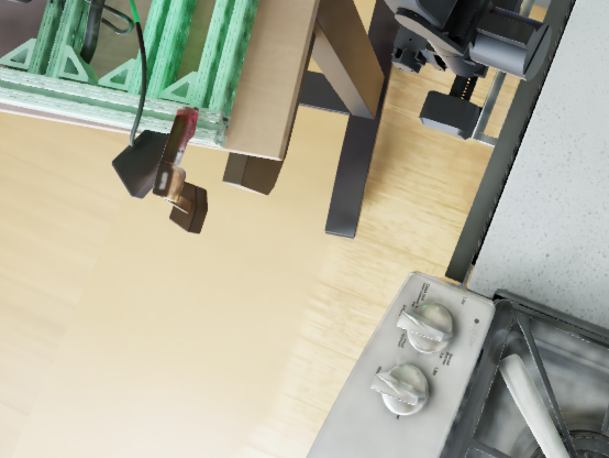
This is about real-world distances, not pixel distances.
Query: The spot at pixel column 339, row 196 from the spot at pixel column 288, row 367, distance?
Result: 0.4 m
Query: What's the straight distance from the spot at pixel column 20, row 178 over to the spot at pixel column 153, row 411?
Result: 0.7 m
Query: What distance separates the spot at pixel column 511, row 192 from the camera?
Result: 0.8 m
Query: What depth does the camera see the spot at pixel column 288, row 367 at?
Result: 1.7 m
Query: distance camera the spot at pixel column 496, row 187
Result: 0.8 m
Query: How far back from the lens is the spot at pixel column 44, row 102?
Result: 0.9 m
